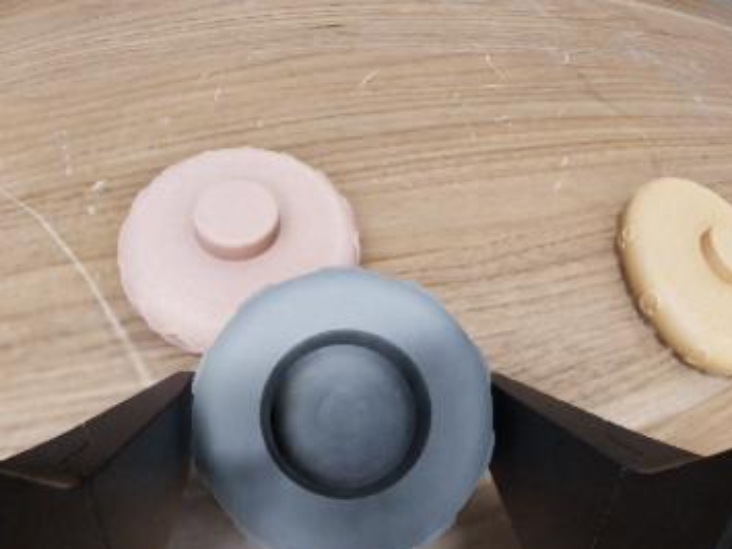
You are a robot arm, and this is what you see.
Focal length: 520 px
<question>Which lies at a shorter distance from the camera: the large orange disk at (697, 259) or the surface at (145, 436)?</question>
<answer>surface at (145, 436)</answer>
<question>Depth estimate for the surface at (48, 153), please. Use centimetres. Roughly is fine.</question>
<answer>18</answer>
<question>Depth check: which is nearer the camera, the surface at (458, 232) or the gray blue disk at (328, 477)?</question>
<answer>gray blue disk at (328, 477)</answer>
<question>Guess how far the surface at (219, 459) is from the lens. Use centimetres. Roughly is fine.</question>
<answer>9</answer>
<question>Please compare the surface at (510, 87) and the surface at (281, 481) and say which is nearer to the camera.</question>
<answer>surface at (281, 481)</answer>
